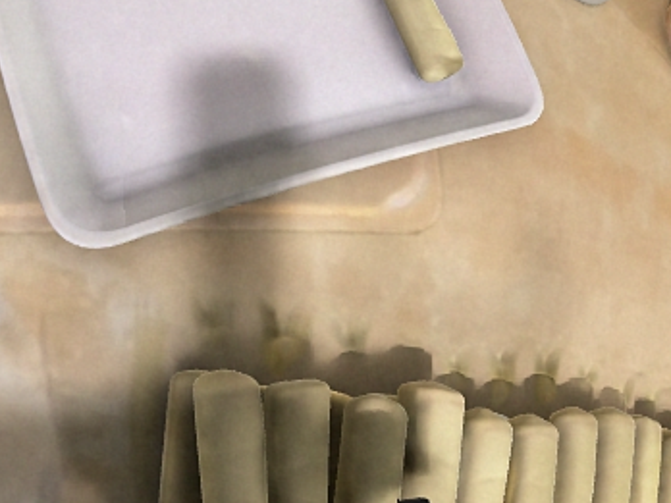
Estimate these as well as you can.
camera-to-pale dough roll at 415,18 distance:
29.9 centimeters
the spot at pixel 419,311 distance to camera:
28.9 centimeters
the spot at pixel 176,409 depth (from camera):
21.8 centimeters
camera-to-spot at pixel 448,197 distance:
30.9 centimeters
